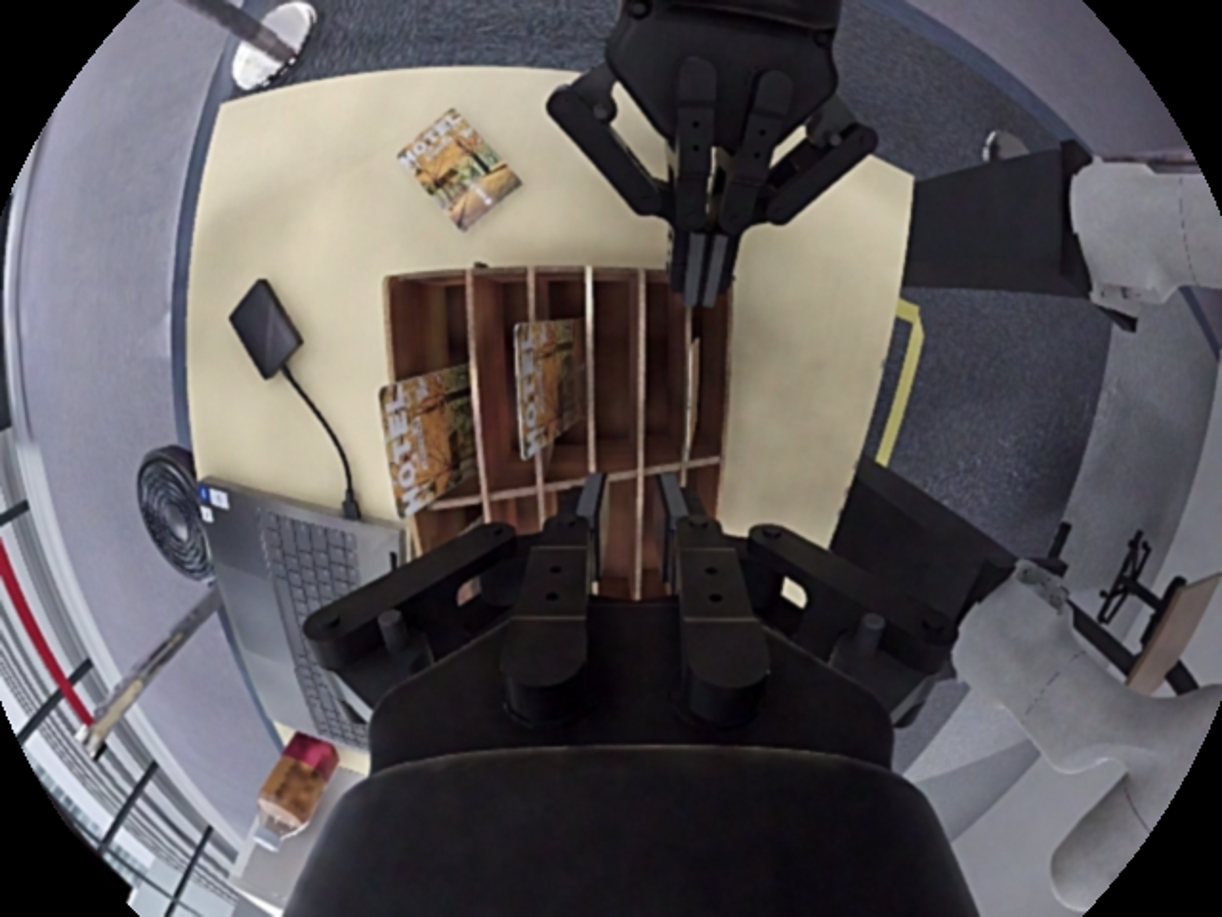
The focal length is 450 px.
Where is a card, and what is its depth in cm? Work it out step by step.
Location: (550, 386)
Endpoints: (550, 321), (553, 438)
Size in pixels = √((553 - 550)² + (438 - 321)²) = 117 px
Physical size ≈ 5.3 cm
Distance from the camera = focal length · physical size / size in pixels = 450 · 5.3 / 117 = 20.4 cm
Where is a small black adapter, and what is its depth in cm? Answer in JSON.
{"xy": [264, 316], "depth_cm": 26.7}
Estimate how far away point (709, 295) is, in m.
0.184
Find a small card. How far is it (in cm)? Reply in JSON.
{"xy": [463, 170], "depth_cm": 25.4}
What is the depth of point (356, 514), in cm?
32.2
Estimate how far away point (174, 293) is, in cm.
87.3
